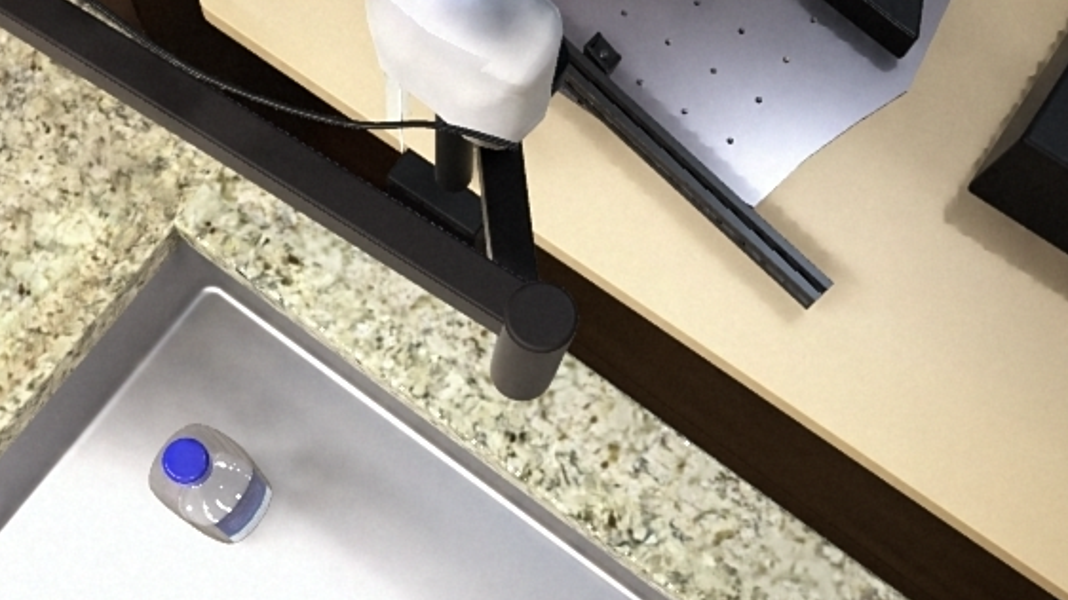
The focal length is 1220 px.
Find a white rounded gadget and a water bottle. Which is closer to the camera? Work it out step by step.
White rounded gadget: at (504, 61), depth ≈ 50.3 cm
Water bottle: at (234, 473), depth ≈ 83.0 cm
Depths: 50.3 < 83.0
Closer: white rounded gadget
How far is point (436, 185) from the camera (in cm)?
89.4
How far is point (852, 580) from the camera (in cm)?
79.9
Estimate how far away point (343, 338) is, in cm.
81.9
